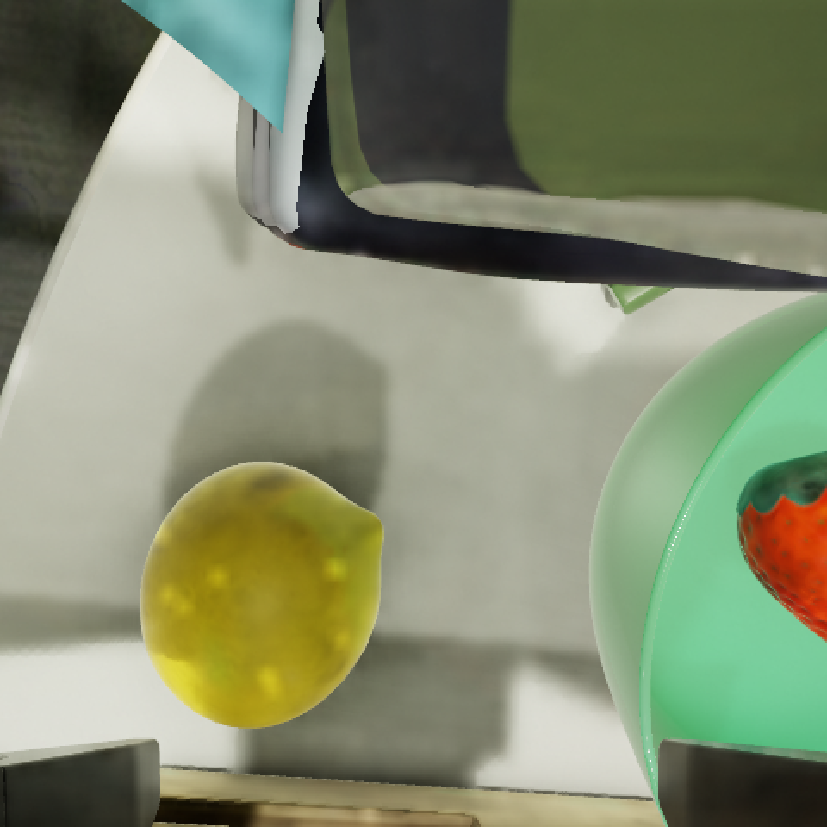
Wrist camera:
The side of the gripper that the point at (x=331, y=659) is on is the left.
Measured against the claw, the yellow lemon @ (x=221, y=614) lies left.
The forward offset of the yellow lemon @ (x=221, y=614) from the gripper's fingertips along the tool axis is 43 millimetres.
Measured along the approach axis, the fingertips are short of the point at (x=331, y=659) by 50 millimetres.
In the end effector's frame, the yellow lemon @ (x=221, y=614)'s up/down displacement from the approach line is 12 millimetres up.
